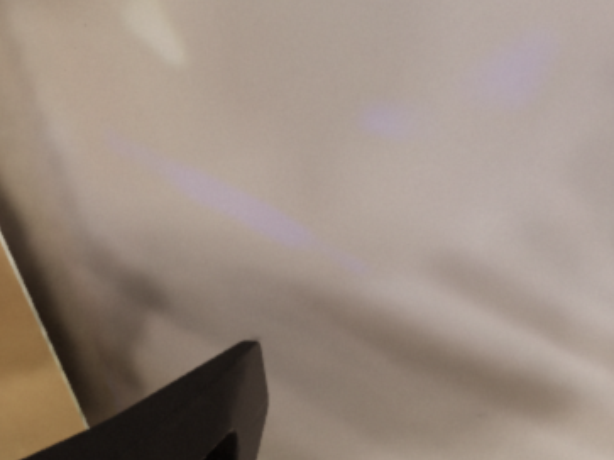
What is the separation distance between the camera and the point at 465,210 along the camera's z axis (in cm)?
17.0

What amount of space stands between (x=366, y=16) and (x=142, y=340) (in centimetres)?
12.4

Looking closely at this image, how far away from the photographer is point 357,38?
150 mm

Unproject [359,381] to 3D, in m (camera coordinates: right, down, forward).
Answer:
(0.017, 0.047, 0.214)

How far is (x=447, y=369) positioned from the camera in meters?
0.205

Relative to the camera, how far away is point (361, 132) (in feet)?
0.537

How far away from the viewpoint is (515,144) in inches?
6.17

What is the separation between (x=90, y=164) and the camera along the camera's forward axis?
7.28 inches

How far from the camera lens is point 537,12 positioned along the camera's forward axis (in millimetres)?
138

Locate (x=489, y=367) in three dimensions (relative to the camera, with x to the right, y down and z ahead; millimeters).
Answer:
(55, 42, 201)

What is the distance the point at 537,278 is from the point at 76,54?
126mm

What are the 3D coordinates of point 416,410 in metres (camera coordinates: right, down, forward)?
(0.036, 0.058, 0.217)

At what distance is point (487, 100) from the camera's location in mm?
152

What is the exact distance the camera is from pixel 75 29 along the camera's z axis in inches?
6.44

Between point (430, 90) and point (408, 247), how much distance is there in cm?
4.6
